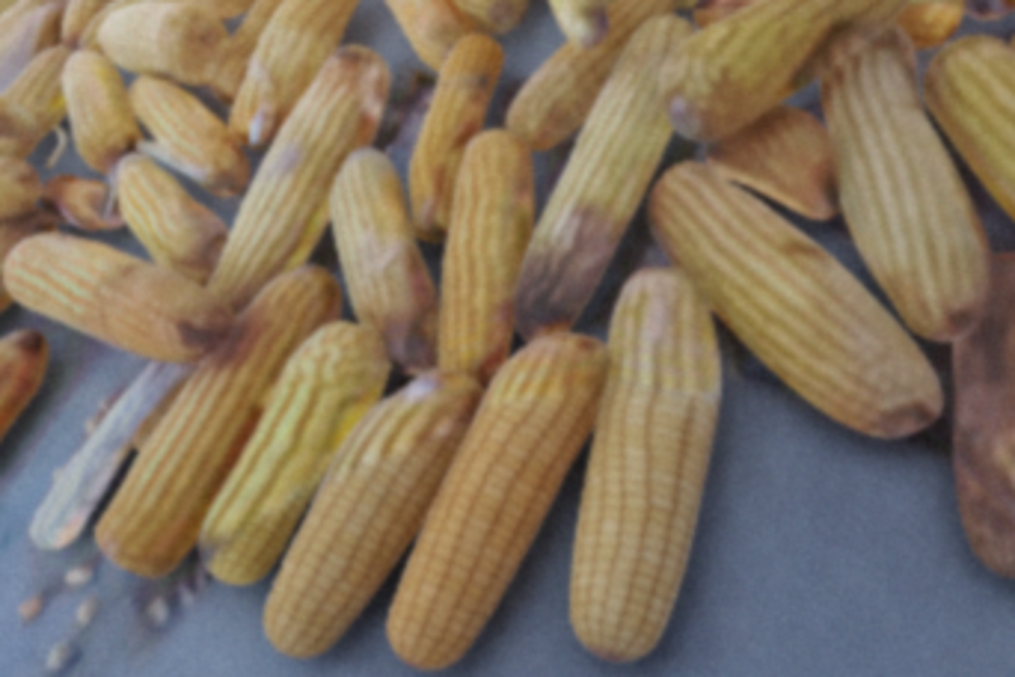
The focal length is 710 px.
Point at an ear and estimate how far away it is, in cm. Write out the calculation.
Pixel: (384, 494)
Opposite edges: (321, 487), (415, 534)
Apparent span = √((415 − 321)² + (534 − 487)²) = 105 px
Actual span ≈ 4.5 cm
Depth = focal length × actual span ÷ apparent span = 710 × 4.5 ÷ 105 = 30.4 cm
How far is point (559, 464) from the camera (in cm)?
29.5
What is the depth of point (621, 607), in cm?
24.8
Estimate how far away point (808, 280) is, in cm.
29.4
